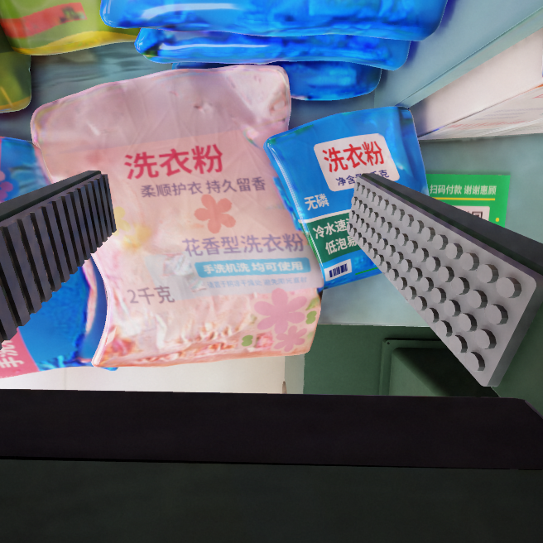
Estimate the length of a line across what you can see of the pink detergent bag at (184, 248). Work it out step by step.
Physical size ~ 32.9 cm
Edges: (154, 73), (204, 363)
Size in the image = sqrt((204 - 154)**2 + (363 - 73)**2) = 294 px
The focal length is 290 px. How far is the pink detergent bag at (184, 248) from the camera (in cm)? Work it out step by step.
Depth = focal length * physical size / size in the image = 290 * 32.9 / 294 = 32.5 cm
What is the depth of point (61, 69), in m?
0.376
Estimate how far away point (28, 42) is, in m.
0.334
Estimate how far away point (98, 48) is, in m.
0.373
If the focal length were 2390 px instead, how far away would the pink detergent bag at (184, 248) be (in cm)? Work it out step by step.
Depth = focal length * physical size / size in the image = 2390 * 32.9 / 294 = 267.5 cm
